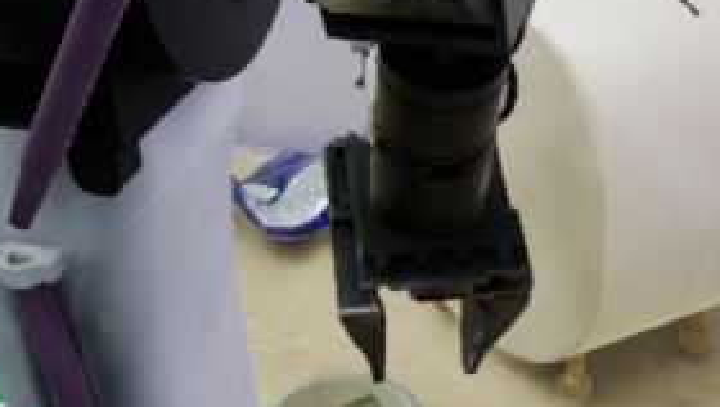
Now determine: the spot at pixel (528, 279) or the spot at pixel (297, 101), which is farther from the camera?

Looks like the spot at pixel (297, 101).

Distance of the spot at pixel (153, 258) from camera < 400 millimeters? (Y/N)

Y

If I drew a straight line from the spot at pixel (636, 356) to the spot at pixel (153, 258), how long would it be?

About 611 millimeters.

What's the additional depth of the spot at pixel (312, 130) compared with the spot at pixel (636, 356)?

About 349 millimeters.

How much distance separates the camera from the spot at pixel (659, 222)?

Roughly 682 millimeters from the viewpoint.

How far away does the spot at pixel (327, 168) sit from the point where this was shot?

Maybe 619 millimeters.

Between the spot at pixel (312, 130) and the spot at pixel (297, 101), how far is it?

Best guess: 31 millimeters.

